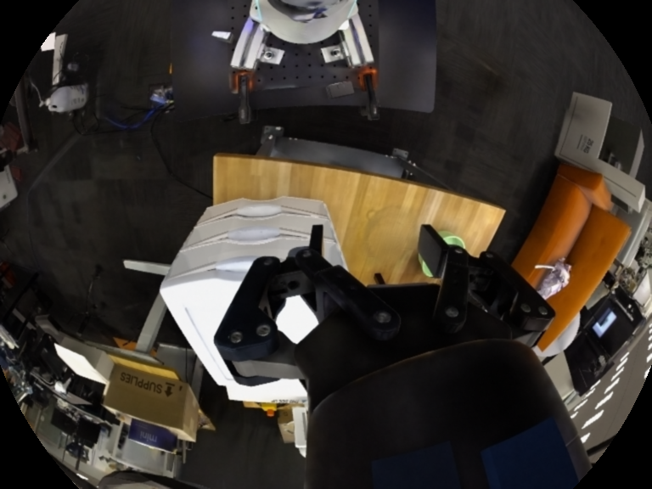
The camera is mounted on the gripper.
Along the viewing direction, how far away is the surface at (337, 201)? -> roughly 57.7 cm
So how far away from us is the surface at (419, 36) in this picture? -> roughly 36.4 cm
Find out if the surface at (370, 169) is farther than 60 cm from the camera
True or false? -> true
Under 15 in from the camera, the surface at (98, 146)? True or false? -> false
